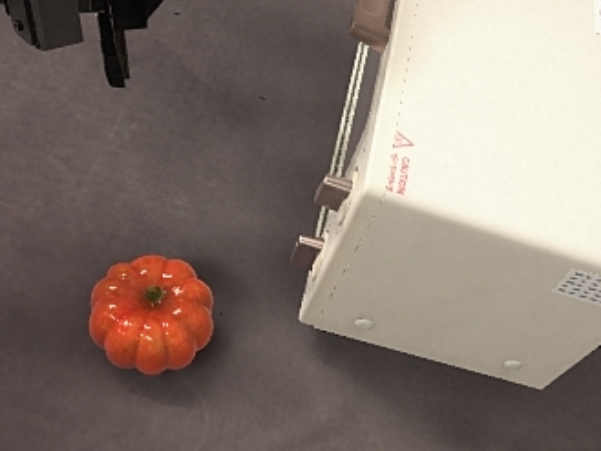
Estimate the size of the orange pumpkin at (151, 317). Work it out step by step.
Actual size ≈ 8.1 cm
Edges: (151, 255), (151, 374)
Size in the image = 374 - 255 = 119 px
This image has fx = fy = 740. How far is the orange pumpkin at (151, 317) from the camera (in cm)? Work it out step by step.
Distance = focal length * actual size / size in the image = 740 * 8.1 / 119 = 50.4 cm
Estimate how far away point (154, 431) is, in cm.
50.8
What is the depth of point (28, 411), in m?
0.488
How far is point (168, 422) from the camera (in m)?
0.514
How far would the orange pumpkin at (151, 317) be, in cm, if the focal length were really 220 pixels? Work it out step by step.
Distance = focal length * actual size / size in the image = 220 * 8.1 / 119 = 15.0 cm
